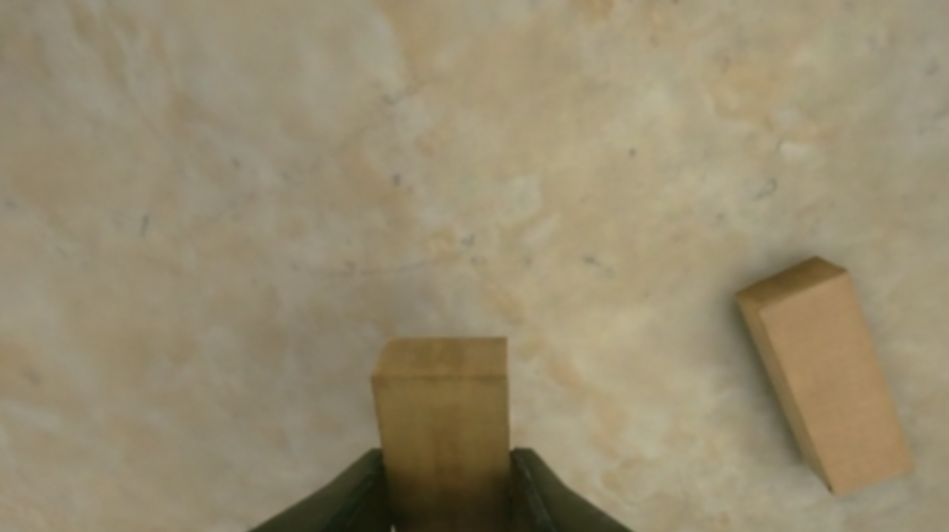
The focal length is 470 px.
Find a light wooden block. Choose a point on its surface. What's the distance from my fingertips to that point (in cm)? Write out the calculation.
Where the fingertips would meet: at (452, 514), depth ≈ 10.8 cm
Light wooden block: at (442, 508), depth ≈ 9.8 cm
Forward = object depth − fingertip depth = 9.8 − 10.8 = -1.0 cm
Right of the fingertips ≈ -0.2 cm
Down from the fingertips ≈ -0.6 cm
Straight-line distance = √(forward² + right² + down²) = √((-1.0)² + (-0.2)² + (-0.6)²) = 1.2 cm
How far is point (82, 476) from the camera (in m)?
0.194
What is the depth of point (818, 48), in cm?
12.3
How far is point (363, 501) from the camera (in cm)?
7.8
